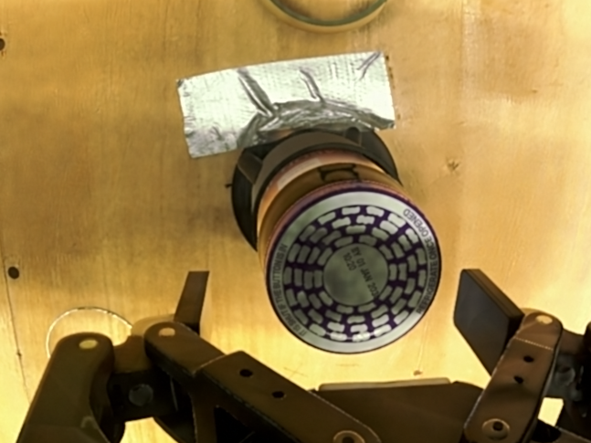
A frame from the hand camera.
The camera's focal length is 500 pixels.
Please report the distance between the lens and pixel 393,69. In meters, please. About 0.278 m
Please report the distance between the lens and pixel 543,72. In meters, please. About 0.272 m
Need to align with pixel 393,69: what's my horizontal and vertical correction? In meters, please. Right: 0.058 m, then up: 0.075 m
